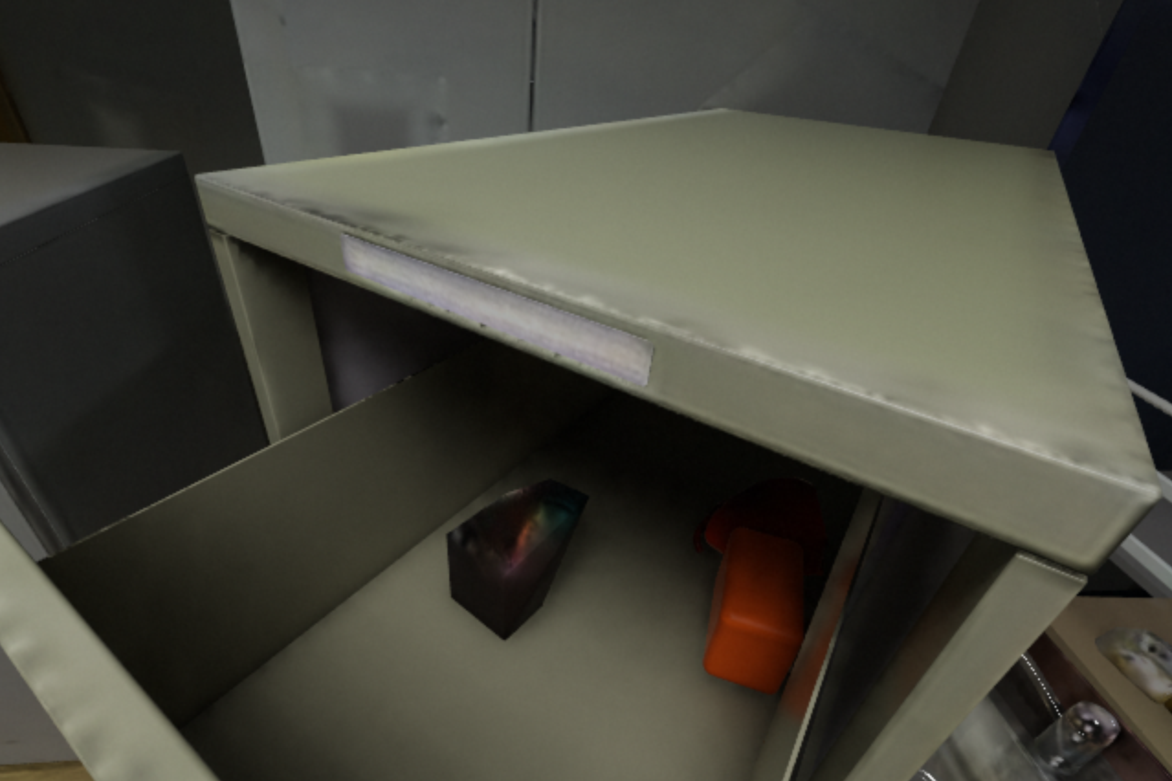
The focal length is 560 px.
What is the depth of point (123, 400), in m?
0.634
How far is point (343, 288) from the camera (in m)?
0.381
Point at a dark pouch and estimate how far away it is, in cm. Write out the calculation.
Location: (525, 556)
Opposite edges: (455, 528), (556, 571)
Apparent size = √((556 - 455)² + (571 - 528)²) = 110 px
Real size ≈ 8.2 cm
Distance from the camera = focal length · real size / apparent size = 560 · 8.2 / 110 = 41.7 cm
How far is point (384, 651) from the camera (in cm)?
42.4
